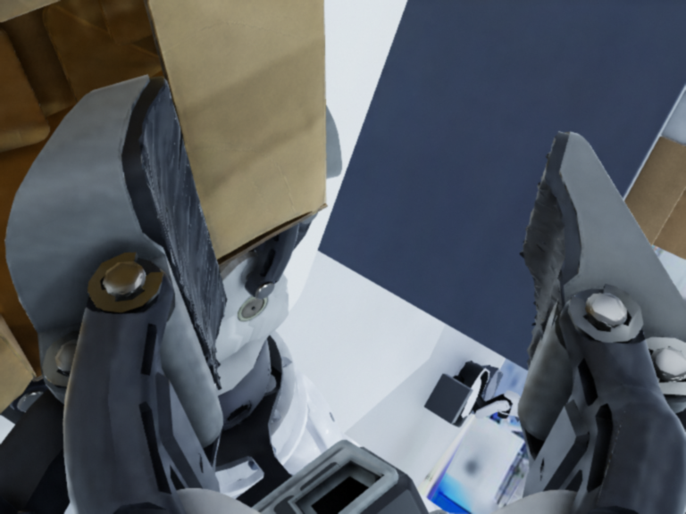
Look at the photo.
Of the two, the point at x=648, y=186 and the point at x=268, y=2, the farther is the point at x=648, y=186.
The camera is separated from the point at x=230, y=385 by 23.9 cm.
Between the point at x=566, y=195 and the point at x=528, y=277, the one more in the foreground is the point at x=566, y=195.
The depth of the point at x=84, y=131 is 8.9 cm.
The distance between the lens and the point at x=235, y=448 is 25.8 cm.
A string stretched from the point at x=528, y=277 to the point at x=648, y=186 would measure 25.6 cm.
